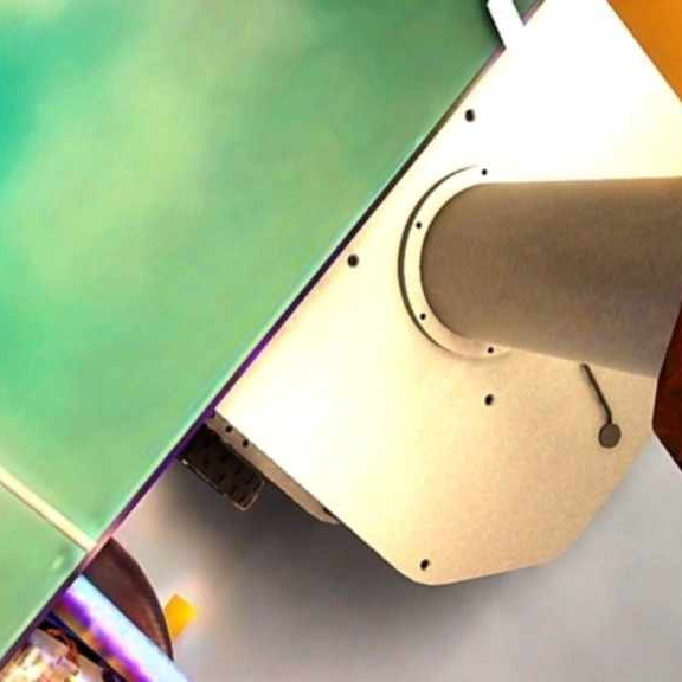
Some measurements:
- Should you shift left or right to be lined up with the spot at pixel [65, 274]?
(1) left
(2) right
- 1
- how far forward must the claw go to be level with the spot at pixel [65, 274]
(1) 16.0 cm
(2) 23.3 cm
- 2
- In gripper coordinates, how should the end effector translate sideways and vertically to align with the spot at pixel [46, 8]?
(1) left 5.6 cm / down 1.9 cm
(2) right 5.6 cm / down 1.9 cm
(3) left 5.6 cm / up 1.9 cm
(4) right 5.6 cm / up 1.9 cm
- 1
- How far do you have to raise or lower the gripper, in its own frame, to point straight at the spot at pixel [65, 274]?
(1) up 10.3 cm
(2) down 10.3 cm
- 2
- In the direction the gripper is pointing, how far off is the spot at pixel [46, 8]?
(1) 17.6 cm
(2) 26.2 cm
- 2
